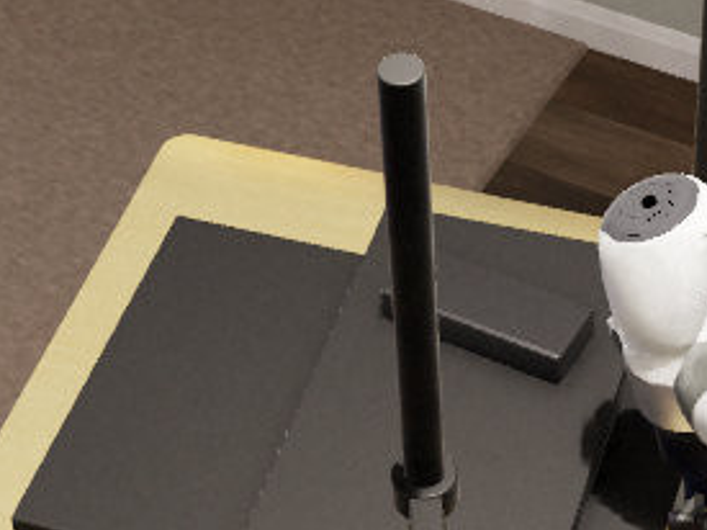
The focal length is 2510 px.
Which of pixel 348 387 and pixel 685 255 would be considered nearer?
pixel 685 255

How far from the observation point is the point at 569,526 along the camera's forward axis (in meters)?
1.857

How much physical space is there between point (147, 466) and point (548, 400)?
1.038 feet

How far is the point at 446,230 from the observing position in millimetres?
2077

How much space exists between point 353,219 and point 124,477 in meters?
0.428

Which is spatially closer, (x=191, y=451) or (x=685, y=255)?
(x=685, y=255)

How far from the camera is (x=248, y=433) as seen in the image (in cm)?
197.1

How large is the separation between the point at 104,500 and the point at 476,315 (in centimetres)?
32.4

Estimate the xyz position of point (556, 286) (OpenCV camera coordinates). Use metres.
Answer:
(0.164, 0.018, 2.025)

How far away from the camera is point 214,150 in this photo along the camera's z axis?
2.352 metres

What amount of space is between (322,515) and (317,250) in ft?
1.001

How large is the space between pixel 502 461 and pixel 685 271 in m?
0.297

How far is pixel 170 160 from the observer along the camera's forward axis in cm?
234.5

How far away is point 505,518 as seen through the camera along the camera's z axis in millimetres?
1865

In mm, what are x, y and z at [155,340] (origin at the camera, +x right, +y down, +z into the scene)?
(-162, 62, 2045)

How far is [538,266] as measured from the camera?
204.2 cm

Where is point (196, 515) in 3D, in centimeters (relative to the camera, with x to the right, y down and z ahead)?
(-12.0, 19.2, 191.7)

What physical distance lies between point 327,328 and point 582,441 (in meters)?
0.250

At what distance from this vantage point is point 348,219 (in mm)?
2278

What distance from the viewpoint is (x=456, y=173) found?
3840 millimetres
